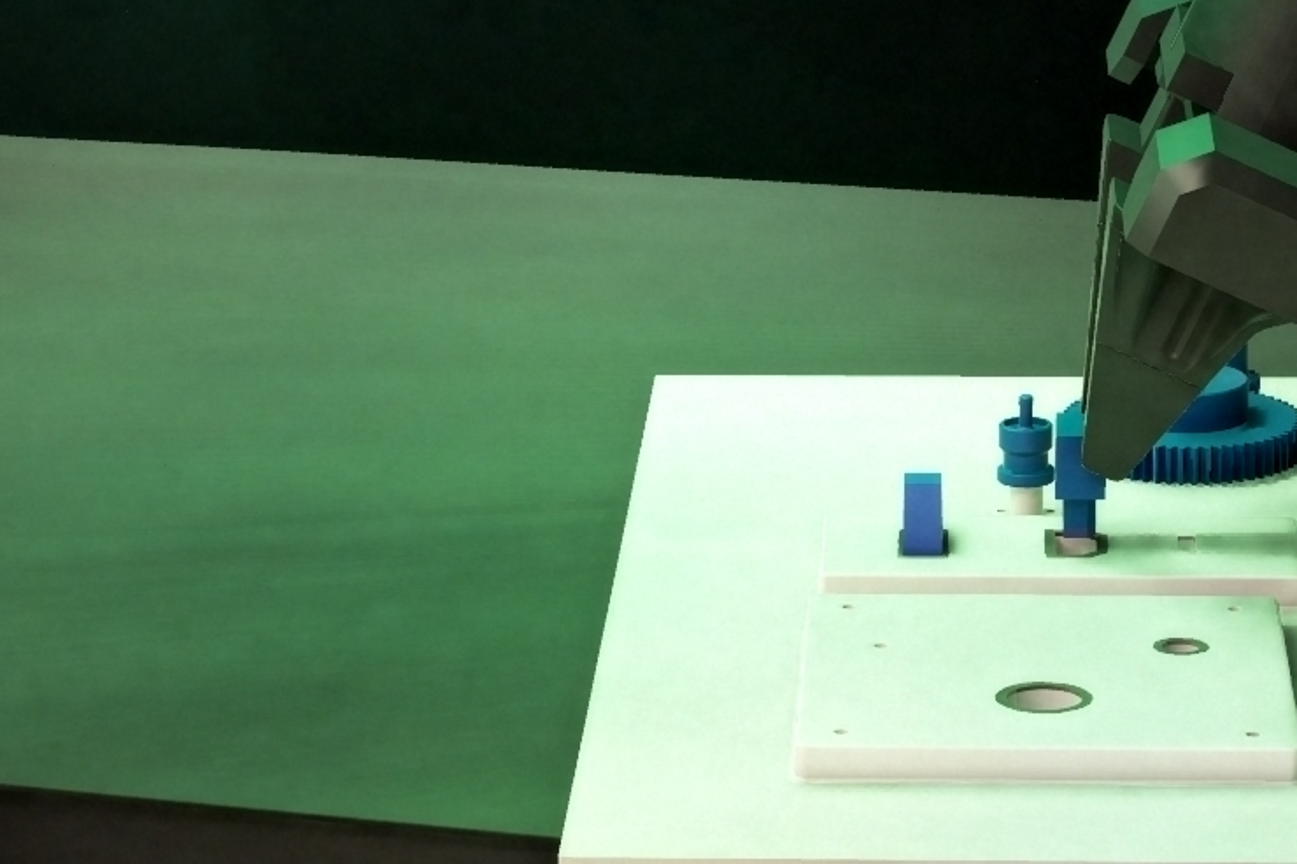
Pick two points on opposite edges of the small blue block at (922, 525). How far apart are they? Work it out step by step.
True size ~ 2.1 cm
Edge pixels: (922, 473), (922, 555)
Apparent size = 555 - 473 = 82 px
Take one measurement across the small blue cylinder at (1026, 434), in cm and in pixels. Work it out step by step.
True size ~ 2.3 cm
Edge pixels: (1026, 394), (1026, 487)
Apparent size = 487 - 394 = 93 px
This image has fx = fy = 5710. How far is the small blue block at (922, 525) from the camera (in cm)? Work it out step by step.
Depth = focal length * true size / apparent size = 5710 * 2.1 / 82 = 146.2 cm
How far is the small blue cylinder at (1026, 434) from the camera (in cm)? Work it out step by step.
Depth = focal length * true size / apparent size = 5710 * 2.3 / 93 = 141.2 cm
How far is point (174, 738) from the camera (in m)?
1.302
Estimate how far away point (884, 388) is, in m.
1.562
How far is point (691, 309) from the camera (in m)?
1.671
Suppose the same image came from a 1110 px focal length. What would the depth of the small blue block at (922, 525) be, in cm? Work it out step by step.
Depth = focal length * true size / apparent size = 1110 * 2.1 / 82 = 28.4 cm
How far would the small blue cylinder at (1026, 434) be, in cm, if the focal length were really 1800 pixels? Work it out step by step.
Depth = focal length * true size / apparent size = 1800 * 2.3 / 93 = 44.5 cm
